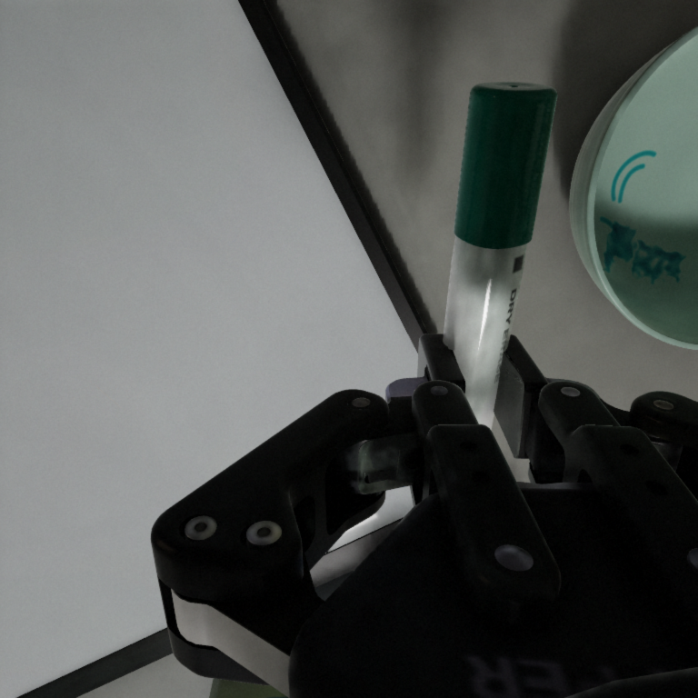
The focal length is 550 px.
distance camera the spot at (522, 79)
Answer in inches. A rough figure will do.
Roughly 11 in.
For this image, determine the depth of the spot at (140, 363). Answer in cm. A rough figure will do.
Maybe 31 cm.
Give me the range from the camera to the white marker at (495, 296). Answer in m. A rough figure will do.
Approximately 0.14 m.
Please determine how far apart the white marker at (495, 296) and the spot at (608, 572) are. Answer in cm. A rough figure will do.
Roughly 8 cm.
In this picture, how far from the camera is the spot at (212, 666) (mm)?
It's 87 mm away.
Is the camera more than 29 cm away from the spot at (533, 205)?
nope
